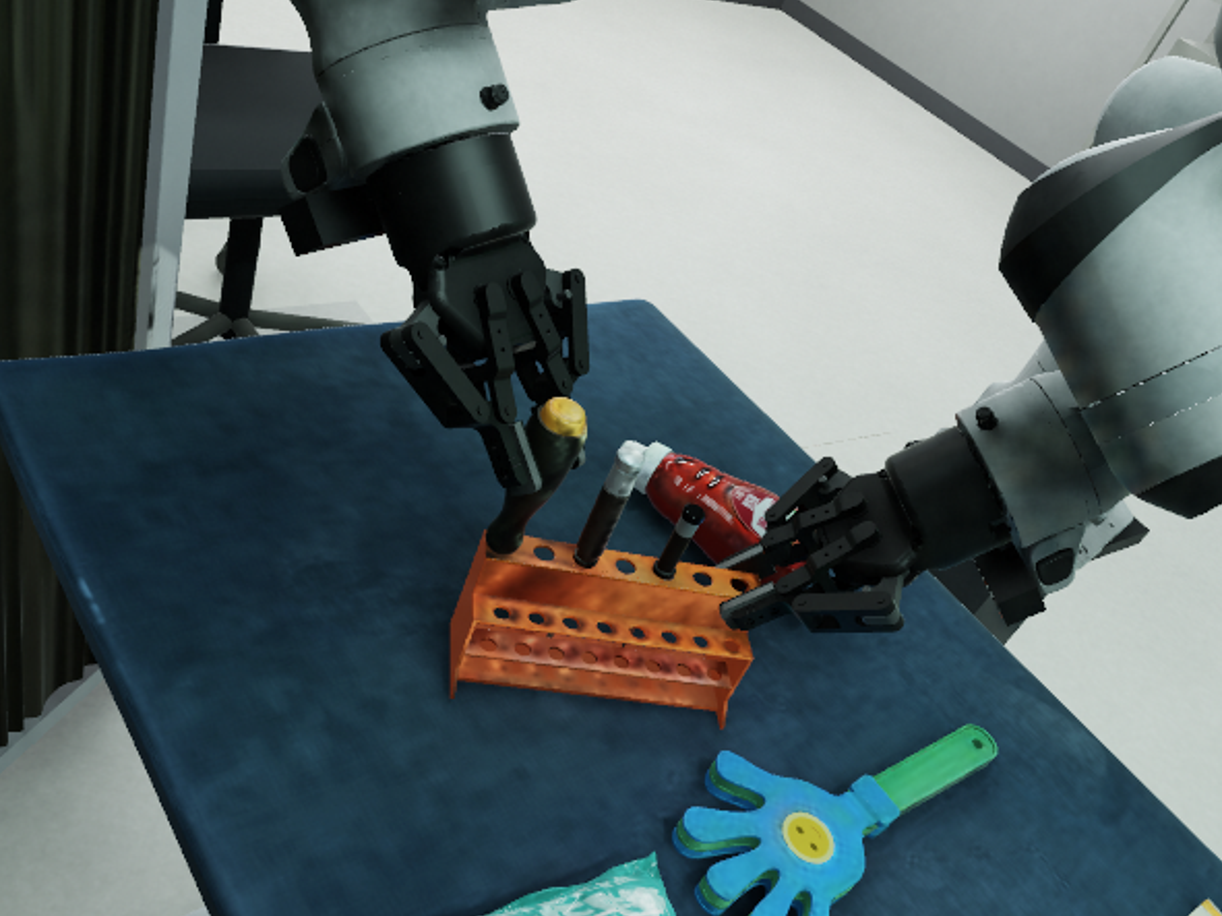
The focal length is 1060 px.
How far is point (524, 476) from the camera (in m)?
0.54
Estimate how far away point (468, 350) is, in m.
0.53
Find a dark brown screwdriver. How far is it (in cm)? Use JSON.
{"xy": [551, 443], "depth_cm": 53.7}
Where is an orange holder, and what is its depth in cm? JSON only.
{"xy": [470, 658], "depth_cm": 64.5}
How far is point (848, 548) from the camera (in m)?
0.62
